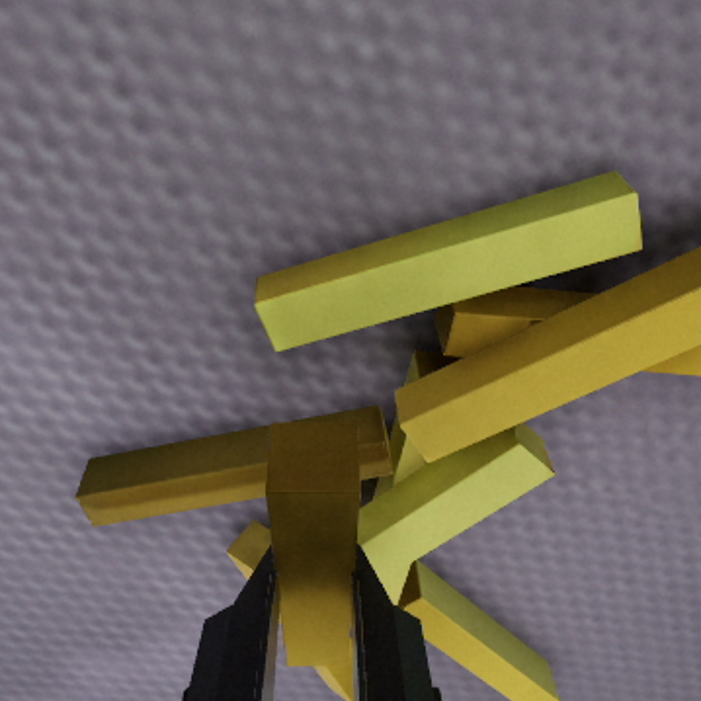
(1) Give the depth of the surface at (41, 186) relative to the camera. Give it in cm. Round it.
Solution: ~18 cm
(2) From the surface at (688, 329), how far is the surface at (168, 364)? Give it in cm. Round it.
Solution: ~15 cm
(3) Which has the lower depth value, the surface at (356, 24) or the surface at (272, 327)?
Solution: the surface at (356, 24)
(4) How far from the surface at (356, 24) is the surface at (272, 327)? Give it in cm. Round it.
Solution: ~8 cm
(5) So how far is the surface at (508, 155) from the surface at (41, 186)? Give it in cm. Round it.
Solution: ~12 cm
(6) I need to know which of the surface at (508, 155) and the surface at (168, 364) is farther from the camera.
Solution: the surface at (168, 364)
(7) In terms of distance from the camera, does the surface at (688, 329) exceed the surface at (565, 276)? Answer yes or no.
Solution: no
